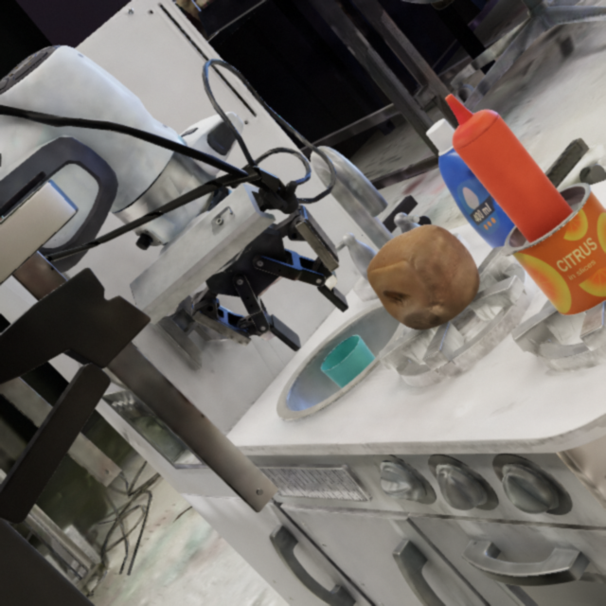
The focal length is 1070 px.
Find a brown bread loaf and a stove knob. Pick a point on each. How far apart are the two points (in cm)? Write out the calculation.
Brown bread loaf: pixel (443, 273), depth ≈ 81.2 cm
Stove knob: pixel (527, 492), depth ≈ 70.6 cm
Offset in the image plane ≈ 15.3 cm
Depth offset = 81.2 - 70.6 = 10.6 cm
Total distance = √(offset in the image plane² + depth offset²) = √(15.3² + 10.6²) = 18.6 cm
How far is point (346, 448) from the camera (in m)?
0.863
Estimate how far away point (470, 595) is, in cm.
93.0
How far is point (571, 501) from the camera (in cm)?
69.6
